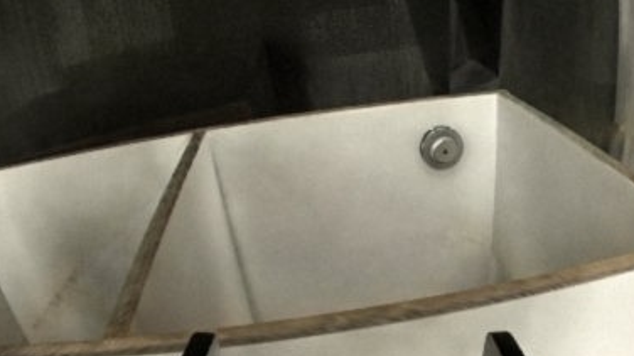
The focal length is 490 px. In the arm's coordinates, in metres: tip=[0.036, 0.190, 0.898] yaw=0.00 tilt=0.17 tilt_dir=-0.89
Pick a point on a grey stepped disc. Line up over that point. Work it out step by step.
Grey stepped disc: pixel (435, 140)
Spot straight below the gripper: (286, 32)
Gap right in the picture: about 0.132 m
Gap up in the picture: about -0.049 m
Picture right, in the arm's axes = (cos(yaw), sin(yaw)) = (cos(0.00), sin(0.00)) = (1.000, 0.000)
Picture up, in the arm's axes = (-sin(yaw), cos(yaw)) = (0.000, 1.000)
Move = gap right * picture right + gap up * picture up = 0.132 * (1.000, 0.000) + (-0.049) * (0.000, 1.000) = (0.132, -0.049) m
Goal = tip + move = (0.036, 0.190) + (0.132, -0.049) = (0.168, 0.141) m
Length of the move = sqrt(0.132^2 + (-0.049)^2) = 0.141 m
Lined up before the move (within 0.02 m)? 0.141 >= 0.02, so no
